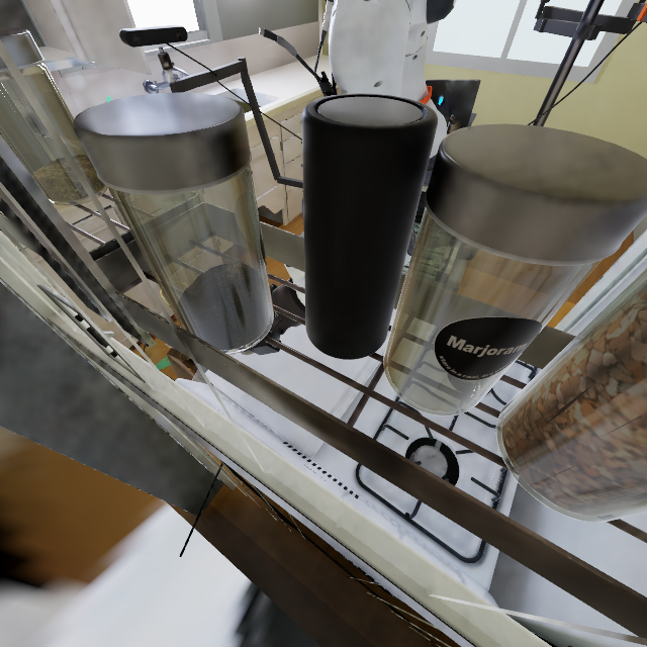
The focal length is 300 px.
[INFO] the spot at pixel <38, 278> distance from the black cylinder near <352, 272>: 500 millimetres
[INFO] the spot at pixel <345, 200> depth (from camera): 83 millimetres
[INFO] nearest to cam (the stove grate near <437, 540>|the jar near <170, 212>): the jar
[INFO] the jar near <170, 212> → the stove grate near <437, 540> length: 600 millimetres
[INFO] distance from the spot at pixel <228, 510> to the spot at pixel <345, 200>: 1532 millimetres
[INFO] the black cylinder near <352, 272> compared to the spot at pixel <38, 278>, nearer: the black cylinder near <352, 272>
